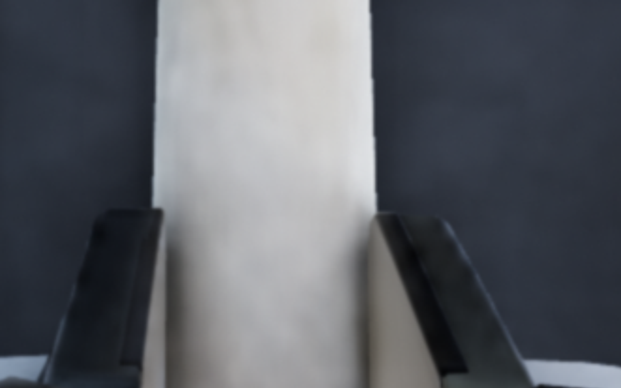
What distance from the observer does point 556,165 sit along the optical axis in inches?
5.94

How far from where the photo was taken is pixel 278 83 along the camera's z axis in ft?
0.365

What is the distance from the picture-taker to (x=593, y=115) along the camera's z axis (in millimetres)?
153

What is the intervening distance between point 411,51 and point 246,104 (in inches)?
1.85

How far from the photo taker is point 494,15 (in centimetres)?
15.4

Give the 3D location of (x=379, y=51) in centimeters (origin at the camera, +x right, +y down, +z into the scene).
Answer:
(0.9, -1.9, 15.1)

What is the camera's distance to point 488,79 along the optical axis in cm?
15.2

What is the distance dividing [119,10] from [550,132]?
2.40 inches

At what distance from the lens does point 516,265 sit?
0.486ft

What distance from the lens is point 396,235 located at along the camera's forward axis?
99 millimetres

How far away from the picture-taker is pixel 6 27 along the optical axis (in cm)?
14.7

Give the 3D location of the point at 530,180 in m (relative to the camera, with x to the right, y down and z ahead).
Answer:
(0.029, -0.002, 0.150)

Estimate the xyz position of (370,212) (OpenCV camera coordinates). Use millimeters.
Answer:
(6, 2, 110)

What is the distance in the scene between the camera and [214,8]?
0.112 meters

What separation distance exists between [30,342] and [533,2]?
0.082 meters

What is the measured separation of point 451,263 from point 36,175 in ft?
0.230
